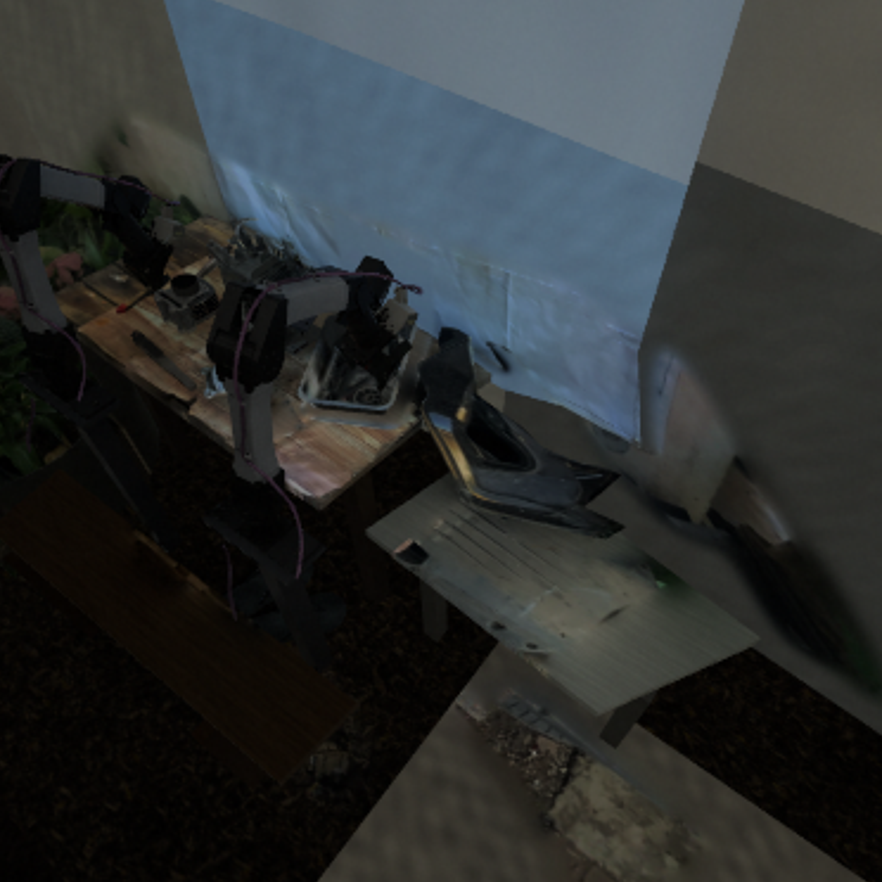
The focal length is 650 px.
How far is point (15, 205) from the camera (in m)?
1.134
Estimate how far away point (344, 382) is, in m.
1.442
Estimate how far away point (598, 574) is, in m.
1.348
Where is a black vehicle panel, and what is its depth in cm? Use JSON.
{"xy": [496, 461], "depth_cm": 140.7}
